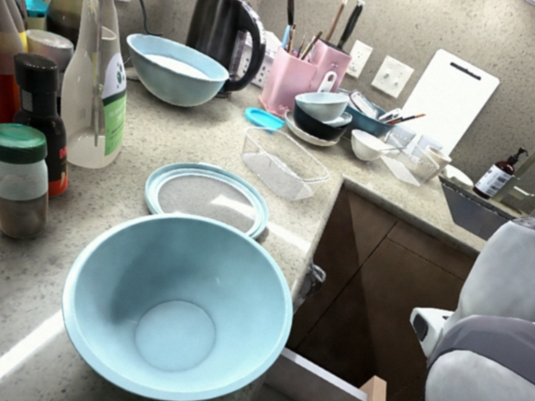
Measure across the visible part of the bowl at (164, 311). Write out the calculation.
Actual size ≈ 17.7 cm
Opposite edges: (61, 307), (292, 307)
Size in the image = 292 − 61 = 231 px
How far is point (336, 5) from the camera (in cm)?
114.4
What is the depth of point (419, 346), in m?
1.02
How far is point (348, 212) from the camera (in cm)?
86.7
